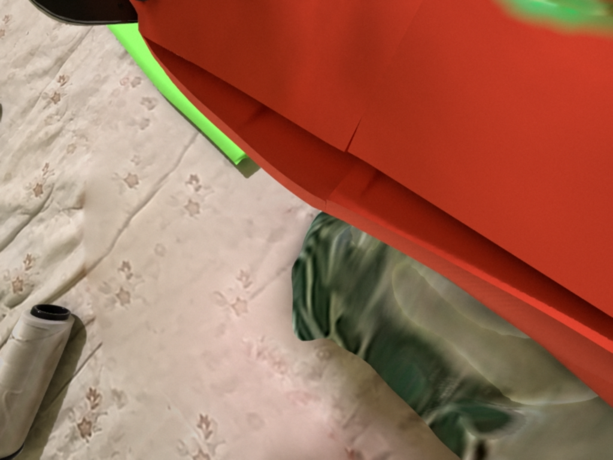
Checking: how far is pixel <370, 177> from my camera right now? around 9.9 cm
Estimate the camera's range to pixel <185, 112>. around 28.8 cm
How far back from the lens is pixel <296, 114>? around 8.5 cm
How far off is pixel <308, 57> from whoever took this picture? around 7.7 cm
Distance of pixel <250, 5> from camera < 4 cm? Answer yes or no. no
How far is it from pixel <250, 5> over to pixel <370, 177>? around 5.8 cm
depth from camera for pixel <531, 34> around 6.1 cm
